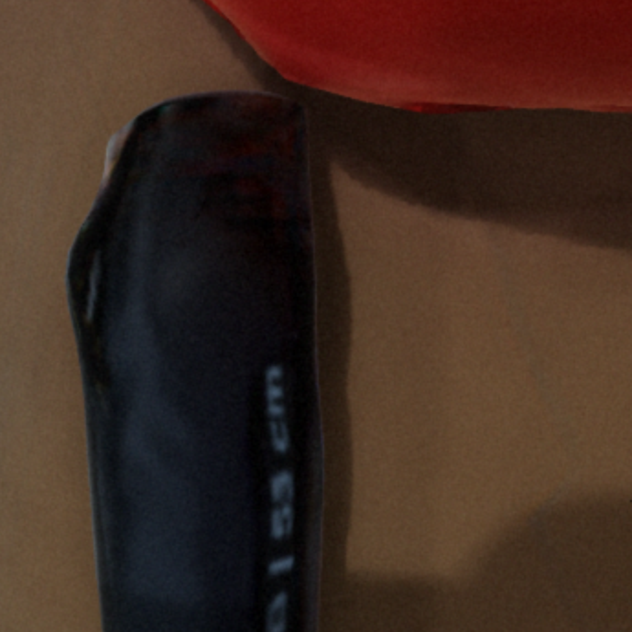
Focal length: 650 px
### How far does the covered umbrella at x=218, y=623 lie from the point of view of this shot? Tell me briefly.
Depth: 135 mm.

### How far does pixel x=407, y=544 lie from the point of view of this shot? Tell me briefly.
Depth: 179 mm.

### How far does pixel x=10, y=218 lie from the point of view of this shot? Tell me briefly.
Depth: 184 mm.

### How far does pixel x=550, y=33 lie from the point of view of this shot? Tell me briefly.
Depth: 89 mm.

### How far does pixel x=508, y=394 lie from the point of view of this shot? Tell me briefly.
Depth: 176 mm.

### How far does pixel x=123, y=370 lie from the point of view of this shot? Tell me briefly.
Depth: 130 mm.

